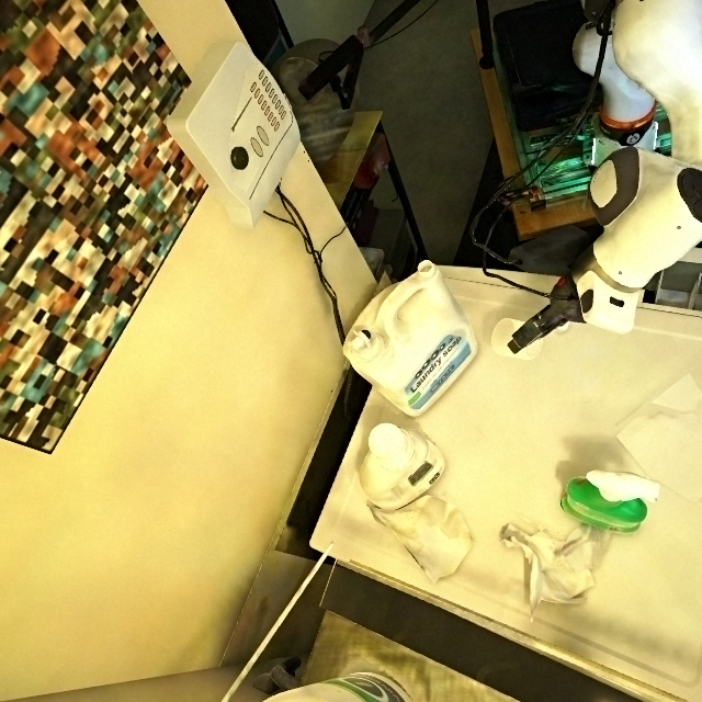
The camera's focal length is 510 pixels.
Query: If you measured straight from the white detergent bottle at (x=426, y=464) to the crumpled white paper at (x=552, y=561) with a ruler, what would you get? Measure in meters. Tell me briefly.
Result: Just about 0.256 m.
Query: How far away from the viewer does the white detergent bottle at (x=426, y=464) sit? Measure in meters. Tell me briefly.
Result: Approximately 0.887 m.
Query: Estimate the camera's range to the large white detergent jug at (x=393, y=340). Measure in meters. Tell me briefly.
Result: Maybe 0.906 m.
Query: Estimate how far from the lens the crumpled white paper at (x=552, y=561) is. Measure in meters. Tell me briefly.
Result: Close to 0.850 m.
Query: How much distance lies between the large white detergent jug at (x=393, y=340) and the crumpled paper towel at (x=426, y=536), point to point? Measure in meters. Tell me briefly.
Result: About 0.359 m.
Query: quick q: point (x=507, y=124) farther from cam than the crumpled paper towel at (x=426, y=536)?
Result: Yes.
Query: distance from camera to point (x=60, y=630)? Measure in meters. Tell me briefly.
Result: Close to 0.663 m.
